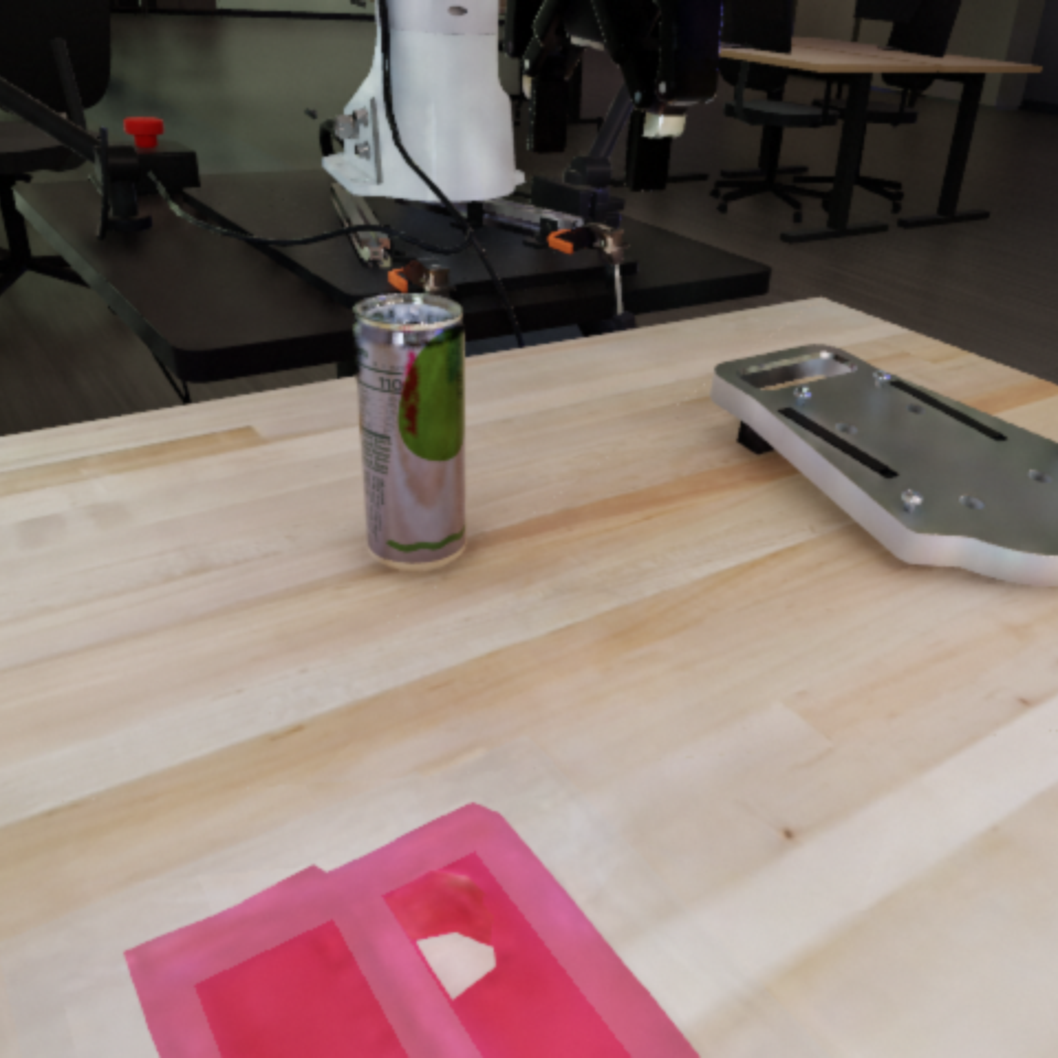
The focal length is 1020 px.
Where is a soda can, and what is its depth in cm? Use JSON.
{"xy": [417, 402], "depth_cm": 48.4}
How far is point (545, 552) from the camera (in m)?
0.562
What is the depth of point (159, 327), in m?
0.772
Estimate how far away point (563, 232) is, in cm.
97.1
